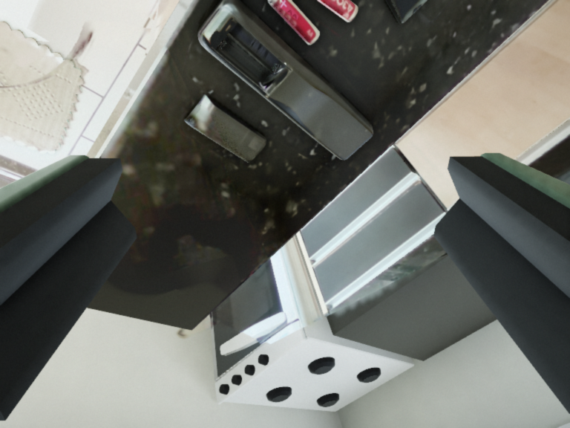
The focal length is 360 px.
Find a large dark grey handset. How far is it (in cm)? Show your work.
Location: (314, 101)
Edge pixels: (210, 13), (357, 149)
Span in pixels = √((357 − 210)² + (149 − 13)²) = 200 px
Physical span ≈ 19.6 cm
Depth = focal length × physical span / span in pixels = 360 × 19.6 / 200 = 35.3 cm
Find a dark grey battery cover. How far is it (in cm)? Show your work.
Location: (211, 125)
Edge pixels: (194, 107), (258, 153)
Span in pixels = √((258 − 194)² + (153 − 107)²) = 79 px
Physical span ≈ 7.9 cm
Depth = focal length × physical span / span in pixels = 360 × 7.9 / 79 = 36.0 cm
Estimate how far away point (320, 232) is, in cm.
130.9
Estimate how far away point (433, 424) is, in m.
1.31
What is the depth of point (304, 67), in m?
0.32
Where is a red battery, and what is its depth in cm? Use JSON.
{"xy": [295, 13], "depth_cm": 29.2}
